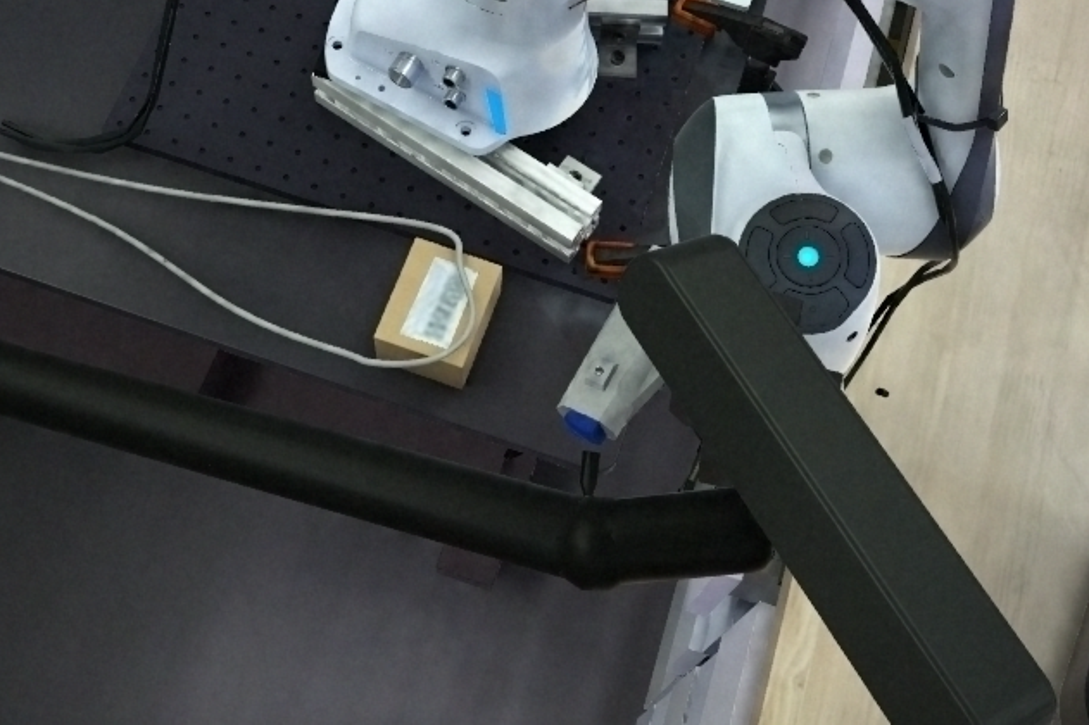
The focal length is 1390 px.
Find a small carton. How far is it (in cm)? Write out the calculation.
Position in the image: (428, 273)
Endpoints: (391, 294), (465, 325)
Apparent span = √((465 - 391)² + (325 - 294)²) = 80 px
True span ≈ 6.3 cm
Depth = focal length × true span / apparent span = 1390 × 6.3 / 80 = 109.5 cm
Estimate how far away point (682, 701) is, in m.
1.24
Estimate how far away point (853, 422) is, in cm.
40.9
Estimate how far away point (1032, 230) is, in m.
1.02
